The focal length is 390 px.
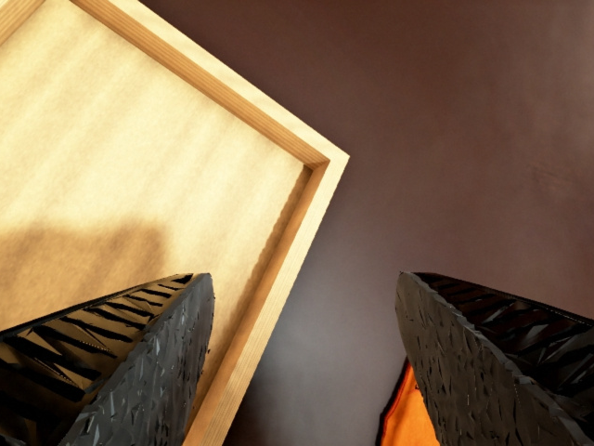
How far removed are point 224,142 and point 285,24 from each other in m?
0.09

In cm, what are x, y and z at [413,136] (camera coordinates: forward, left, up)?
(24.8, -7.3, 5.5)

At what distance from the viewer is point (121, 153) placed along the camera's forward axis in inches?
6.30

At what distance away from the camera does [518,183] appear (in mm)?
287

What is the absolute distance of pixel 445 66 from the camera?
27.3 cm

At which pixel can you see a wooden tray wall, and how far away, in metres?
(290, 258), 0.167 metres

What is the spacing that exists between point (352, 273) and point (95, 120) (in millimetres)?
140

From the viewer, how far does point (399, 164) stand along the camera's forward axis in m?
0.24

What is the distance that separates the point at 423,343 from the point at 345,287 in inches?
5.66

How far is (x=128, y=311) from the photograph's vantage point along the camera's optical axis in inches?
2.08

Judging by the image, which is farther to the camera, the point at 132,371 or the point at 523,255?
the point at 523,255

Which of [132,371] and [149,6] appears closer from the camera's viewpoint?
[132,371]

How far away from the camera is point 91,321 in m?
0.05

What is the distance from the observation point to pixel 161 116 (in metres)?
0.17

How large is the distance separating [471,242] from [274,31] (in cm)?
17.6

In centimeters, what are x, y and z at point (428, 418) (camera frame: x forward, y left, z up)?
(20.8, -6.9, -10.3)

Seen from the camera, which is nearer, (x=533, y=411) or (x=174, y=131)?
(x=533, y=411)

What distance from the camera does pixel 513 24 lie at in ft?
1.05
